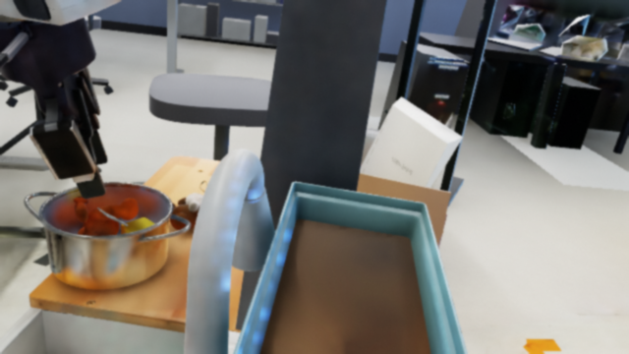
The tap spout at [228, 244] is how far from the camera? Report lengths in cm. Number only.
22.7
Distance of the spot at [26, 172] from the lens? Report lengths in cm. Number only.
199.6
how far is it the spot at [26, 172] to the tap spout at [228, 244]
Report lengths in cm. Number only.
209.8
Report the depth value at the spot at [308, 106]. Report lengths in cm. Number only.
36.9
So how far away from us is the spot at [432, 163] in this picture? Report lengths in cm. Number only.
125.7
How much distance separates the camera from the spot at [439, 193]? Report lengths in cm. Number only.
120.0
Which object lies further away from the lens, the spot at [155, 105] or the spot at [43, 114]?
spot at [155, 105]
